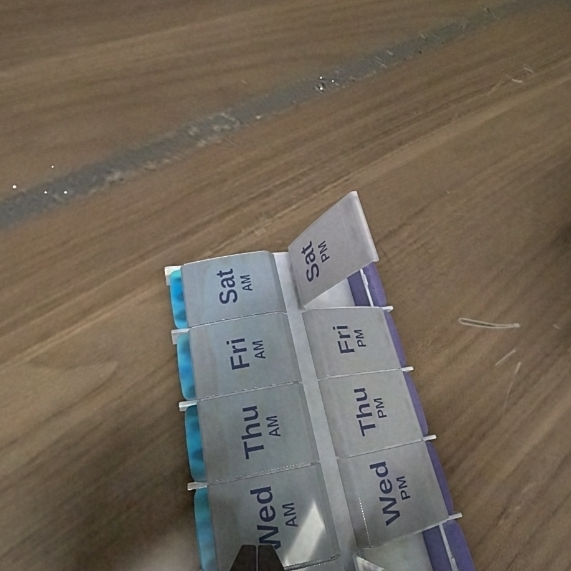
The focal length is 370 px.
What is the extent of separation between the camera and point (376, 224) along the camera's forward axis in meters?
0.24

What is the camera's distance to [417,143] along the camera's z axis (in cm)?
28.0

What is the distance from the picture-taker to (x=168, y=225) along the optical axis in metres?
0.20

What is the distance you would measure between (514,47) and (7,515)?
497 mm

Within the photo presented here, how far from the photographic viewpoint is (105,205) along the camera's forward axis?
0.651 ft

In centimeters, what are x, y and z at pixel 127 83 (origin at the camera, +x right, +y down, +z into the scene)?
(-10.3, -13.0, 24.2)

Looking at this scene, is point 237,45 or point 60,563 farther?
point 237,45

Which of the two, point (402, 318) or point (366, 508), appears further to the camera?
point (402, 318)

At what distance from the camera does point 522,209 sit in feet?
0.90

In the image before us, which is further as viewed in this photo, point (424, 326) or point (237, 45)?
point (237, 45)

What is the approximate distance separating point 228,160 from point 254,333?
0.13 metres

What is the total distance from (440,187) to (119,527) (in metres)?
0.27

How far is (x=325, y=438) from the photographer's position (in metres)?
0.15

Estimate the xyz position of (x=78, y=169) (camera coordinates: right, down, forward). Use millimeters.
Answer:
(-118, -65, 204)

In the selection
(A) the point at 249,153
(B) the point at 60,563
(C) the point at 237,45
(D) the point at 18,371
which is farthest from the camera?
(C) the point at 237,45

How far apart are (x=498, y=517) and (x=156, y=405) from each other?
0.557ft

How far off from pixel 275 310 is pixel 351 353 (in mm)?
39

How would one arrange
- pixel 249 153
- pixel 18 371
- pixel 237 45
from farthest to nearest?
pixel 237 45
pixel 249 153
pixel 18 371

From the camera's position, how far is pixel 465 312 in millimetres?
223

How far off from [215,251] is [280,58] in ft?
0.57

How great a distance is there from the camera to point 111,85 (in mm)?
238

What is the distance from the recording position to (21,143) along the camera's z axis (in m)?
0.20

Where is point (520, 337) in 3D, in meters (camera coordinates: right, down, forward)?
(0.137, 0.032, 0.224)
